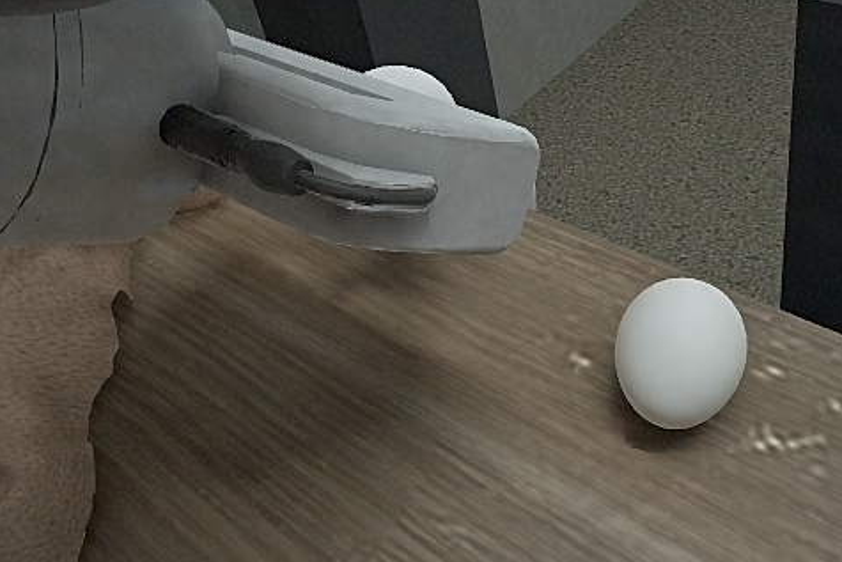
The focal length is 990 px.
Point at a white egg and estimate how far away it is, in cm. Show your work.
Location: (704, 341)
Edge pixels: (680, 278), (680, 429)
Apparent span = 429 − 278 = 151 px
Actual span ≈ 5.1 cm
Depth = focal length × actual span ÷ apparent span = 990 × 5.1 ÷ 151 = 33.4 cm
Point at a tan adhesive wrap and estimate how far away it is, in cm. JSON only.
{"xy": [29, 314], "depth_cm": 41.7}
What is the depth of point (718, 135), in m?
1.83
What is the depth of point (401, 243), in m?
0.25
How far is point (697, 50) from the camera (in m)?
2.05
